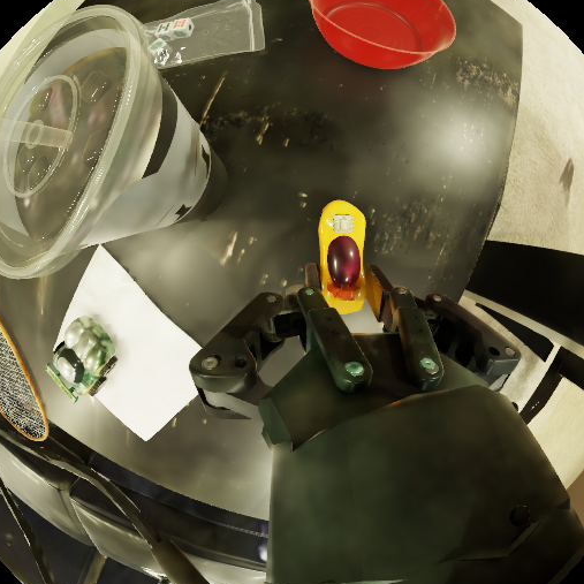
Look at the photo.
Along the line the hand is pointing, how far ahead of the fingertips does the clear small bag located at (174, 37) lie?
6.7cm
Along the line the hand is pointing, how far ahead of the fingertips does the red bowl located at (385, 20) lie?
9.2cm
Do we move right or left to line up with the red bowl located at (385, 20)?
right
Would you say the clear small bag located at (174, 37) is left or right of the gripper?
left
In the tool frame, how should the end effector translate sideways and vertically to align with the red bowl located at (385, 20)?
5.4cm to the right and 23.1cm up
